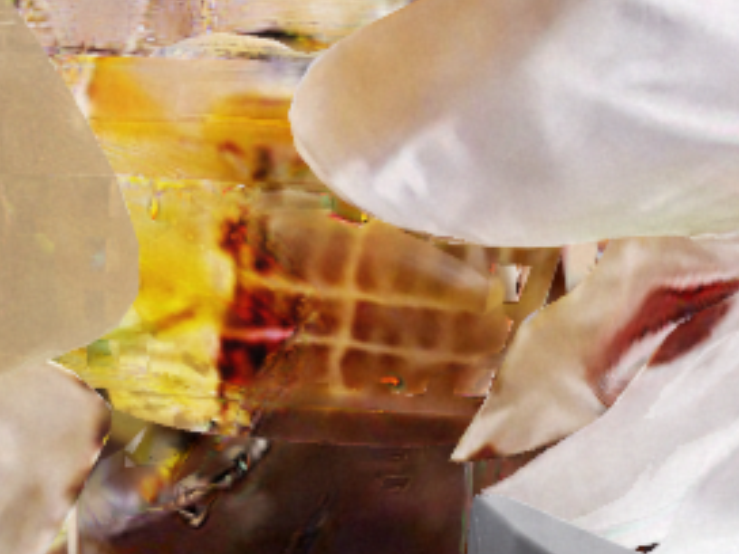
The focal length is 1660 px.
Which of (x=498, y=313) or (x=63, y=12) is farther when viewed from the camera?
(x=63, y=12)

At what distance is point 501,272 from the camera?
656mm

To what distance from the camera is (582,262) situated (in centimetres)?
102.5

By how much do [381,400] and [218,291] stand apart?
0.098 metres

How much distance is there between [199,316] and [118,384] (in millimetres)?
69

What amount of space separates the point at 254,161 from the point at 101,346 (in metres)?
0.175

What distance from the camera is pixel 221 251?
2.080 feet

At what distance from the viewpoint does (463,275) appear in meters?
0.642

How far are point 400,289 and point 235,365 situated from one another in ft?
0.302

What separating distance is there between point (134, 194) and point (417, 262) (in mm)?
111

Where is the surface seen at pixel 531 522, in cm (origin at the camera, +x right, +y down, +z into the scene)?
(1.1, 1.6, 11.1)

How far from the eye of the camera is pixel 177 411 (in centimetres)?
72.8

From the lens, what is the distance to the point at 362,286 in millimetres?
636

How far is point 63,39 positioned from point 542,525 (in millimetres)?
704

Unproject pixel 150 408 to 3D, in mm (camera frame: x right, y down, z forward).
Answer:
(-97, 59, 732)

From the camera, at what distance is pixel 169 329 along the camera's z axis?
2.217ft

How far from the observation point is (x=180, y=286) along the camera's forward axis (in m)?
0.651

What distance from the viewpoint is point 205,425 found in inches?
28.91

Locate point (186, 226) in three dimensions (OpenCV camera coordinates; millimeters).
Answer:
(-70, -19, 634)
